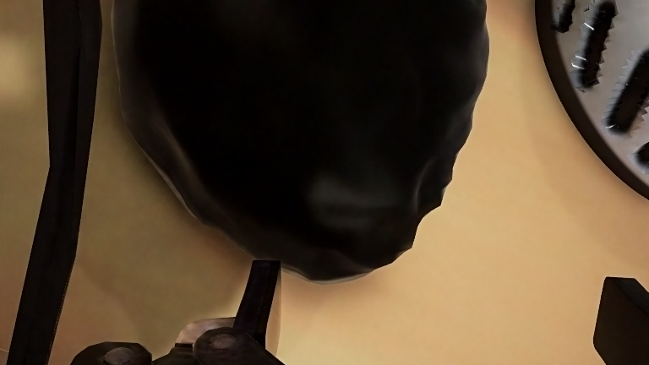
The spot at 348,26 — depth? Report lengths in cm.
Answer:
18.5 cm
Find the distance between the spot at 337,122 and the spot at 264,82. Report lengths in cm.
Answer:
2.7 cm
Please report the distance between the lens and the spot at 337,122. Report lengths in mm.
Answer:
179 mm
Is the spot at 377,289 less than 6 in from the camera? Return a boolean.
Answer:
False
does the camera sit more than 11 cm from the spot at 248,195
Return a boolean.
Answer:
True
